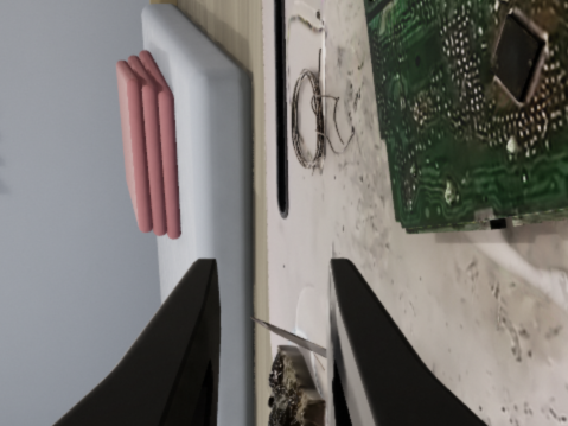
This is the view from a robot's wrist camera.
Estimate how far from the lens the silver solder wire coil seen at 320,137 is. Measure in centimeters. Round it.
It's roughly 34 centimeters from the lens.

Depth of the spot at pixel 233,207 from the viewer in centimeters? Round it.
It's about 166 centimeters away.

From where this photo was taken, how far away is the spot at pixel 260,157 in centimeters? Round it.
I'd estimate 158 centimeters.

